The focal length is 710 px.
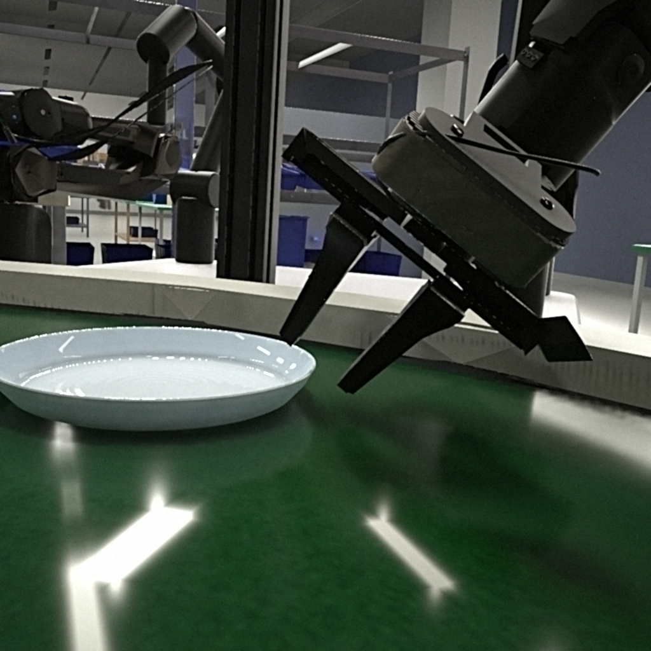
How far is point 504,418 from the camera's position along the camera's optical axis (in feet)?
1.29

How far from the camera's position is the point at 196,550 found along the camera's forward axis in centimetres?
22.7

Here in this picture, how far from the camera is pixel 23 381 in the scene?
1.309 ft

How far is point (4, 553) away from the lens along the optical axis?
0.22 m

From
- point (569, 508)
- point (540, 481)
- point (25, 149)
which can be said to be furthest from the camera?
point (25, 149)

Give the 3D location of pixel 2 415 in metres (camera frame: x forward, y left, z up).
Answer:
(0.351, 0.160, -0.044)

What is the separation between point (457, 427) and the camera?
0.37 m

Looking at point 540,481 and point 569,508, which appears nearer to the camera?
point 569,508

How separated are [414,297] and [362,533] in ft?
0.53

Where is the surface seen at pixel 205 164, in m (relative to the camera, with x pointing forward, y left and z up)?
(1.290, 0.218, 0.292)

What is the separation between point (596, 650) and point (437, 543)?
0.07m

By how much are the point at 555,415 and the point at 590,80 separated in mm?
183

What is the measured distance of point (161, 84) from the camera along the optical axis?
926mm

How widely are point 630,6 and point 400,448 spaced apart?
222 mm

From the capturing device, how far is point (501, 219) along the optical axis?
271mm

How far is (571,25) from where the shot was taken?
0.32 m

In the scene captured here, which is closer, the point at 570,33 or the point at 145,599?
the point at 145,599
